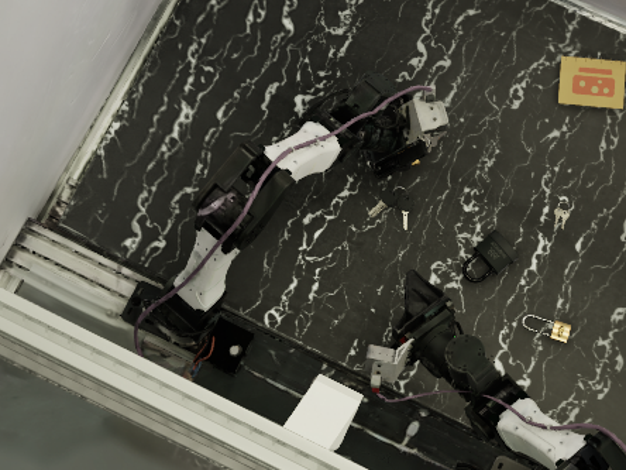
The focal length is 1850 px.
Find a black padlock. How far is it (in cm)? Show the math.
Pixel: (496, 254)
Endpoints: (466, 279), (507, 242)
Apparent size = √((507 - 466)² + (279 - 242)²) = 55 px
Physical size ≈ 8.6 cm
Distance from the camera = focal length · physical size / apparent size = 1850 · 8.6 / 55 = 289.3 cm
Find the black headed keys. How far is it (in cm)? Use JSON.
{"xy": [398, 199], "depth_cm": 293.7}
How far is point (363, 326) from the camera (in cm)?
288.0
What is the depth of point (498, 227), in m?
2.93
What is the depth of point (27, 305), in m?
1.88
